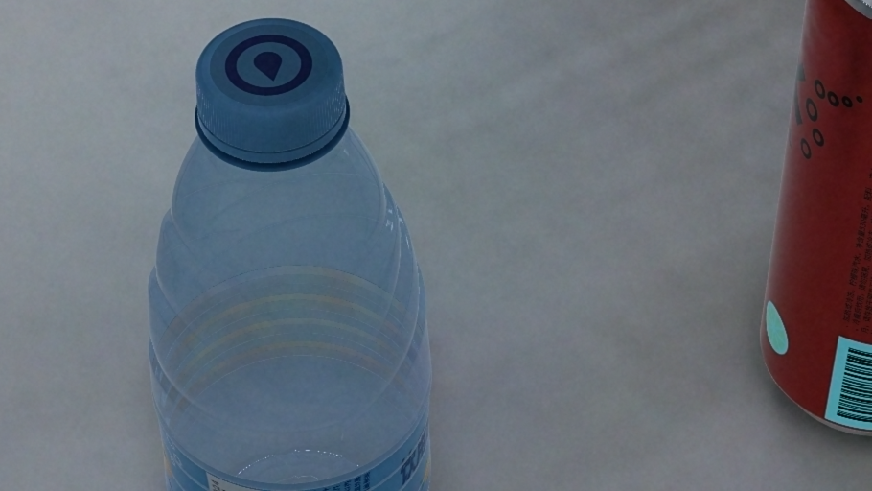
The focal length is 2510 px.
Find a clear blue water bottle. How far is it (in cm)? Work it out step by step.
Location: (291, 258)
Opposite edges: (147, 292), (425, 292)
Size in pixels = 425 − 147 = 278 px
Actual size ≈ 6.2 cm
Distance from the camera = focal length × actual size / size in pixels = 2510 × 6.2 / 278 = 56.0 cm
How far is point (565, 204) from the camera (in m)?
0.713
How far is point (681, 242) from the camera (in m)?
0.702
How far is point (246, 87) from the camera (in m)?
0.516
